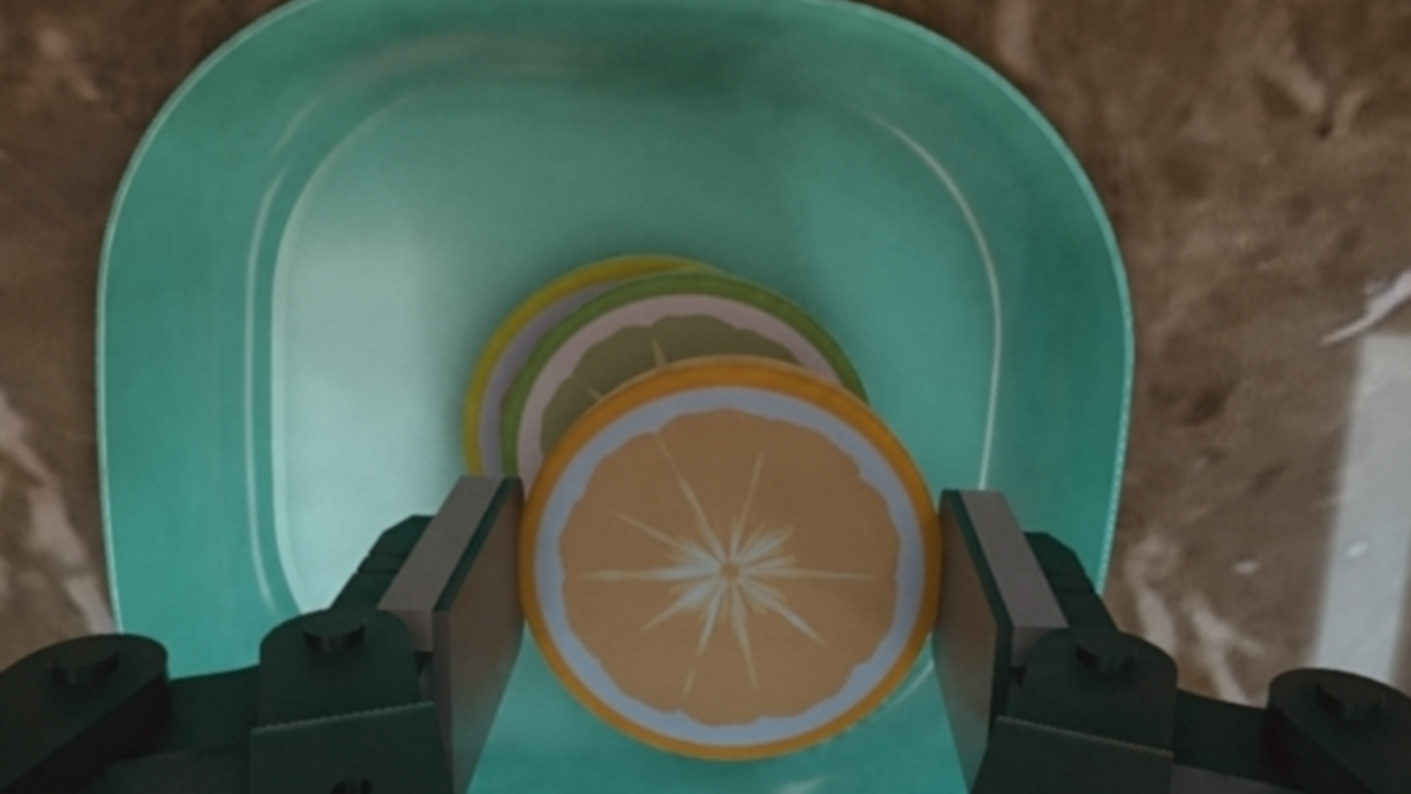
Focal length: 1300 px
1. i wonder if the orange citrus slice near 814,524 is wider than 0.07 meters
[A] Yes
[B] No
B
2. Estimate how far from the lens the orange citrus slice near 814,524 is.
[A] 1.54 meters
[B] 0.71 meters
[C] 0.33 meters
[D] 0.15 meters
D
